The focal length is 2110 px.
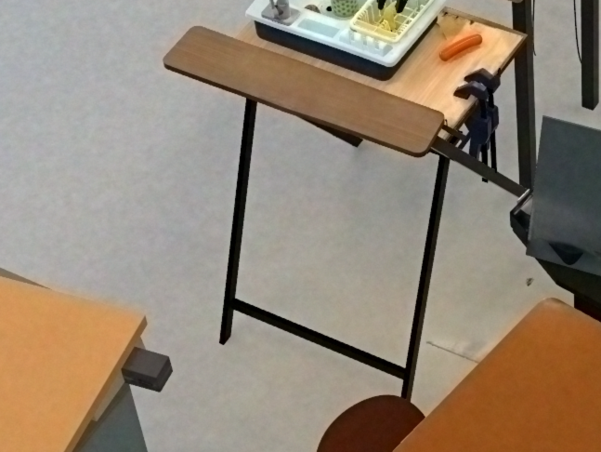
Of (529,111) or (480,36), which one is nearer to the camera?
(480,36)

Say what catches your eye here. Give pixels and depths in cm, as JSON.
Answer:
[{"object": "yellow dish rack", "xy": [359, 25], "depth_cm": 470.5}]

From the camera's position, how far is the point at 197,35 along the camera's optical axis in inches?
185.26

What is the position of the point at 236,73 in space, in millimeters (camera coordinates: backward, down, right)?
(-4610, -332, -139)

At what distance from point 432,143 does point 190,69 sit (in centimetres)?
58.3

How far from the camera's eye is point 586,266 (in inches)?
171.55

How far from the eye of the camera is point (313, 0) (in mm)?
4853

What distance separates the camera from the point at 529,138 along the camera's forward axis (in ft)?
17.317

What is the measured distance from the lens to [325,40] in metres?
4.671

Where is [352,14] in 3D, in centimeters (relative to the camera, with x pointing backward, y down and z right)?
(-479.8, -47.8, 11.8)

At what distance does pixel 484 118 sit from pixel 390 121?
28.3cm

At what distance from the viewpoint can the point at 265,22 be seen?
4.740 m

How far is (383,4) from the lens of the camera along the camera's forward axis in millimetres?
4695

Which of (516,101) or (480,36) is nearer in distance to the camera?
(480,36)

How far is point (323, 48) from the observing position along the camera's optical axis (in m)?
4.700

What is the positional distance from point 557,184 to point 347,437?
26.99 inches

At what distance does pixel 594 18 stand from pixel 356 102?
3.652 ft

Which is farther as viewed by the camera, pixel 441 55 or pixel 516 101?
pixel 516 101
